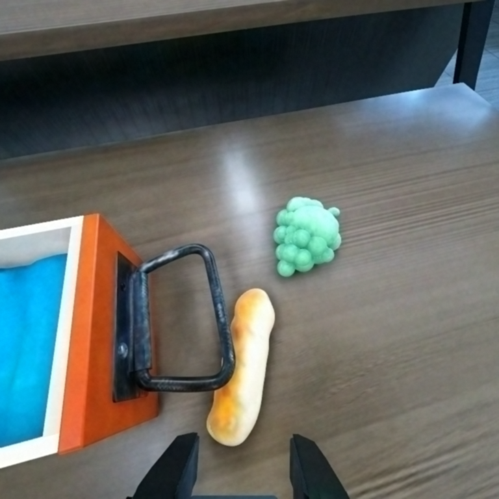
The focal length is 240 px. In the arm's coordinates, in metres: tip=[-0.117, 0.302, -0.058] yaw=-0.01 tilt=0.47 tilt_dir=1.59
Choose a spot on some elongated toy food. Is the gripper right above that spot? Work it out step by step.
Elongated toy food: at (243, 397)
Where the gripper would land: (245, 438)
Gap right in the picture ≈ -0.001 m
Gap up in the picture ≈ 0.025 m
Picture right, in the arm's axes = (cos(yaw), sin(yaw)) = (cos(-0.01), sin(-0.01)) = (1.000, -0.010)
Picture up, in the arm's axes = (-sin(yaw), cos(yaw)) = (0.010, 1.000)
Move = gap right * picture right + gap up * picture up = -0.001 * (1.000, -0.010) + 0.025 * (0.010, 1.000) = (-0.001, 0.025) m
Target = tip + move = (-0.117, 0.302) + (-0.001, 0.025) = (-0.118, 0.327) m
Length of the move = sqrt((-0.001)^2 + 0.025^2) = 0.025 m
Lined up (within 0.02 m)? 0.025 >= 0.02, so no
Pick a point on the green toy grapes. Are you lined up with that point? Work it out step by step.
Green toy grapes: at (308, 219)
Where the gripper would land: (245, 438)
Gap right in the picture ≈ 0.050 m
Gap up in the picture ≈ 0.152 m
Picture right, in the arm's axes = (cos(yaw), sin(yaw)) = (cos(-0.01), sin(-0.01)) = (1.000, -0.010)
Picture up, in the arm's axes = (-sin(yaw), cos(yaw)) = (0.010, 1.000)
Move = gap right * picture right + gap up * picture up = 0.050 * (1.000, -0.010) + 0.152 * (0.010, 1.000) = (0.052, 0.151) m
Target = tip + move = (-0.117, 0.302) + (0.052, 0.151) = (-0.065, 0.453) m
Length of the move = sqrt(0.052^2 + 0.151^2) = 0.160 m
Lined up (within 0.02 m)? 0.160 >= 0.02, so no
